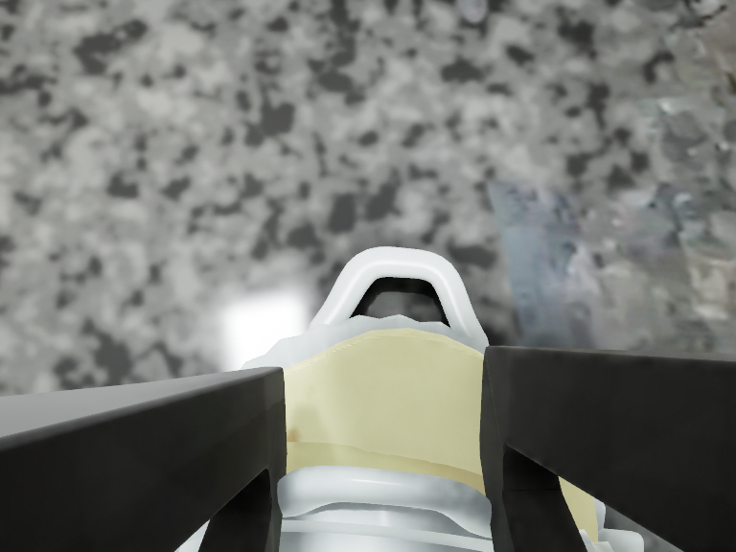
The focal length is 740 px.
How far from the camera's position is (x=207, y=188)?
0.151m

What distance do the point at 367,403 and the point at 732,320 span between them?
0.084m

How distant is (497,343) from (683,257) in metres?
0.043

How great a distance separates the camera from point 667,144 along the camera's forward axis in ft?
0.513

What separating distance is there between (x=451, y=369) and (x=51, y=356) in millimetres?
83

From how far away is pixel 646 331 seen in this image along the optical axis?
0.147 metres

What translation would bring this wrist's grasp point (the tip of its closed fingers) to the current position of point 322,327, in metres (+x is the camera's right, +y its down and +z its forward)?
(-0.010, -0.007, 0.044)

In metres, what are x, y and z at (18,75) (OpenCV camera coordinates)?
(-0.074, -0.042, 0.155)

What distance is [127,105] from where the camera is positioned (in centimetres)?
15.5

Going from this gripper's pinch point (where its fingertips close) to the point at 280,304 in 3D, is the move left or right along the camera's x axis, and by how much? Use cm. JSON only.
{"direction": "left", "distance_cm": 1.9}

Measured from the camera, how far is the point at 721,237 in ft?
0.499

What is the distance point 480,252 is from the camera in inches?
5.90

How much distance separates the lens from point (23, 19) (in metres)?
0.158

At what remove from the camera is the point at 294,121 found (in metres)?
0.155

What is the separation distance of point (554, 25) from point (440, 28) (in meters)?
0.025

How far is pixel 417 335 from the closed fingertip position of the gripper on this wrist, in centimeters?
1.5

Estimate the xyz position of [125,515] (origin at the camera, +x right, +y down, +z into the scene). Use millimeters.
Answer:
(-12, 12, 37)

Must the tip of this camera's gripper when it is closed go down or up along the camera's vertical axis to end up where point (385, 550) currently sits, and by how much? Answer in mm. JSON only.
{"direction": "down", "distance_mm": 18}

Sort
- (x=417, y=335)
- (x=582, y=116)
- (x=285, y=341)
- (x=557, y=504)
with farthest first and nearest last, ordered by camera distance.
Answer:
(x=582, y=116) → (x=285, y=341) → (x=417, y=335) → (x=557, y=504)

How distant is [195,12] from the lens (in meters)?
0.160

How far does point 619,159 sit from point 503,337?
0.046m

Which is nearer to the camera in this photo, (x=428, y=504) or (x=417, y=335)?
(x=428, y=504)

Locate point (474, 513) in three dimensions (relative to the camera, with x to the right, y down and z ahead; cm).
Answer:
(1.2, 2.6, 8.0)

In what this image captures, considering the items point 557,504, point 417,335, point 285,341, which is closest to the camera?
point 557,504

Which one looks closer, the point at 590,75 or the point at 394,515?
the point at 394,515

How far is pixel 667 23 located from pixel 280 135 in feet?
0.291

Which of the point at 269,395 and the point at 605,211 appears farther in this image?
the point at 605,211
